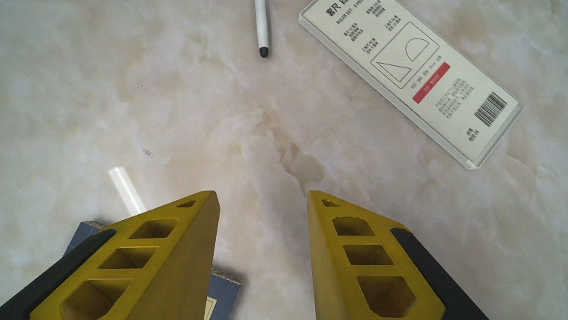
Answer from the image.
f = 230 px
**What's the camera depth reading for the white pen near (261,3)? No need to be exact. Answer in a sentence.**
The camera is 21 cm from the white pen near (261,3).

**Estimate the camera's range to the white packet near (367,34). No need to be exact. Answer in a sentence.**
It's about 21 cm away.

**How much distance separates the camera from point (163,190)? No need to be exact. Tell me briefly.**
Maybe 19 cm.

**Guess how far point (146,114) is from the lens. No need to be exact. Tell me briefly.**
About 20 cm.

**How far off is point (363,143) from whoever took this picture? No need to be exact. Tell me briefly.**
20 cm or so.

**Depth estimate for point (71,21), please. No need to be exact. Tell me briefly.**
About 21 cm.

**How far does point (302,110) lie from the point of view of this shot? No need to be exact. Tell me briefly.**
Close to 20 cm.

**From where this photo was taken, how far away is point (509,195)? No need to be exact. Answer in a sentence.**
I'd estimate 20 cm.

